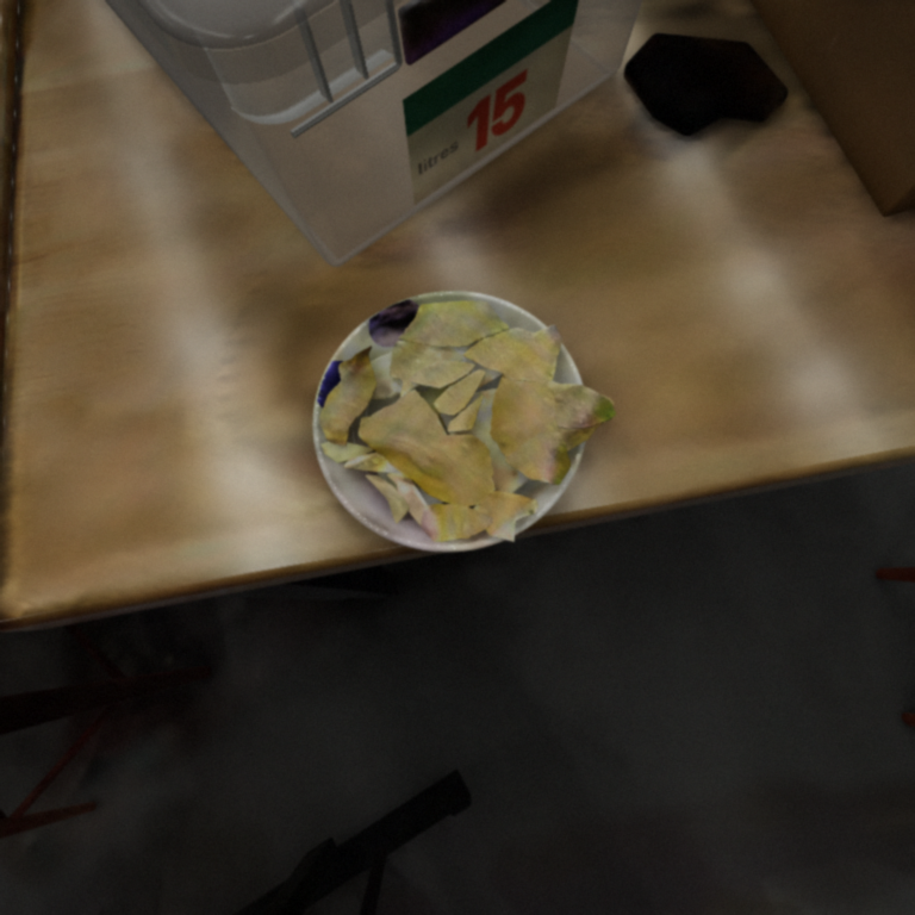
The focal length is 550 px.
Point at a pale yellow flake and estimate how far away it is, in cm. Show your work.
Pixel: (449, 319)
Edges: (406, 327), (502, 321)
Size in the image = √((502 − 406)² + (327 − 321)²) = 96 px
Real size ≈ 5.1 cm
Depth = focal length × real size / size in the image = 550 × 5.1 / 96 = 29.2 cm
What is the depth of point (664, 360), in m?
0.303
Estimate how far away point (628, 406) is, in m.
0.297
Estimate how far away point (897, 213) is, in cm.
31.8
